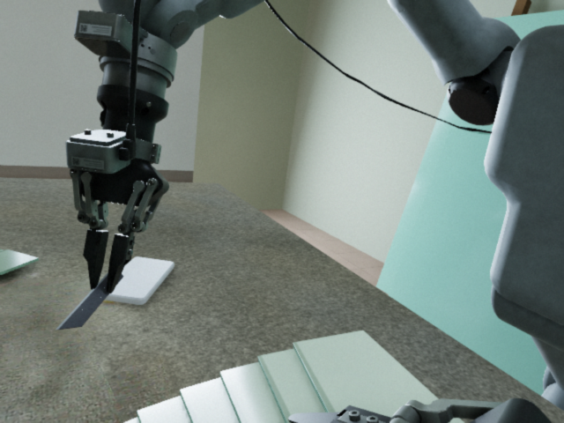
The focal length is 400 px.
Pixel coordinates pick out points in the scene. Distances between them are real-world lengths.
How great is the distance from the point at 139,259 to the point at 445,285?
5.648 feet

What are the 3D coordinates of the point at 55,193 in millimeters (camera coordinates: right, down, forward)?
(-613, -49, 1092)

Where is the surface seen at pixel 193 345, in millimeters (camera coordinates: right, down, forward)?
(-112, 169, 511)

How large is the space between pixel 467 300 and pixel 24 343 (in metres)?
1.895

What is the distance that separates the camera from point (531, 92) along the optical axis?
0.530 metres

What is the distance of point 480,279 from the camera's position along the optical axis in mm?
1893

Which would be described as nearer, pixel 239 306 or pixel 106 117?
pixel 106 117

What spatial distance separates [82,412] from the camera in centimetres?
38.4

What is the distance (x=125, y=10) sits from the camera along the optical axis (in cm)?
39.0

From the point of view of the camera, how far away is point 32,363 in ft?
1.445

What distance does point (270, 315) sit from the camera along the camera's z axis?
60.9 centimetres

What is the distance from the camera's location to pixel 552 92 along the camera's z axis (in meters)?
0.510

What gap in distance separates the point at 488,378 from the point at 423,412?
16.43 inches

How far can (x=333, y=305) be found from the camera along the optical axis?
26.23 inches

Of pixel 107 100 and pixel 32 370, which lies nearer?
pixel 107 100

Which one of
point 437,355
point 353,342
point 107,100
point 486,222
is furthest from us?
point 486,222

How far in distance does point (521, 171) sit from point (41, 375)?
629mm

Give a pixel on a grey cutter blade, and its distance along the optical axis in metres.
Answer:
[100, 295], 0.399 metres
